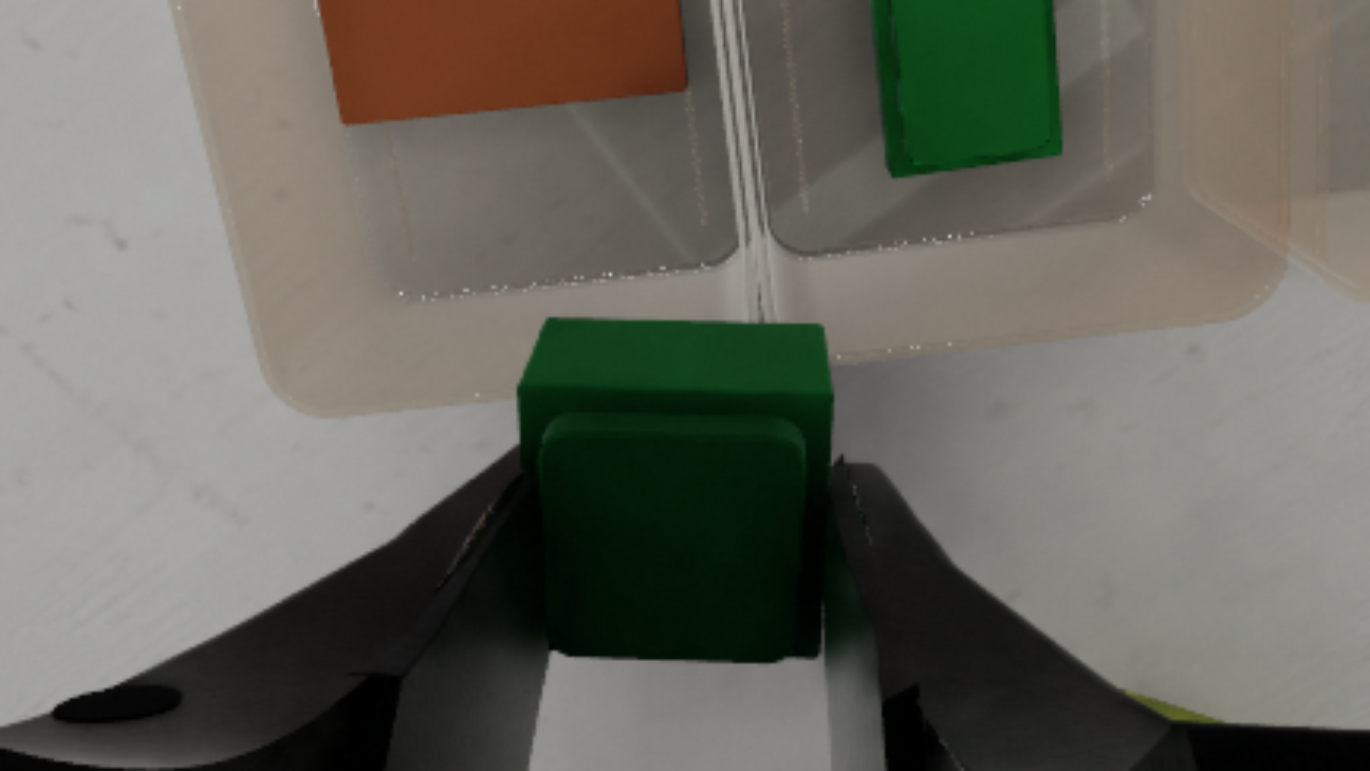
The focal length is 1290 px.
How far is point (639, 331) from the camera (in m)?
0.143
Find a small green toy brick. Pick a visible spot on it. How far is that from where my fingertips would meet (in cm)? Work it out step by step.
Where the fingertips would meet: pixel (677, 451), depth ≈ 14.1 cm
Small green toy brick: pixel (677, 550), depth ≈ 13.0 cm
Ahead = object depth - fingertip depth = 13.0 - 14.1 = -1.1 cm
Right of the fingertips ≈ 0.0 cm
Down from the fingertips ≈ 0.9 cm
Distance = sqrt(ahead^2 + right^2 + down^2) = sqrt((-1.1)^2 + 0.0^2 + 0.9^2) = 1.4 cm
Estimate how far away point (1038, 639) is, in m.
0.091
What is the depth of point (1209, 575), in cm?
28.2
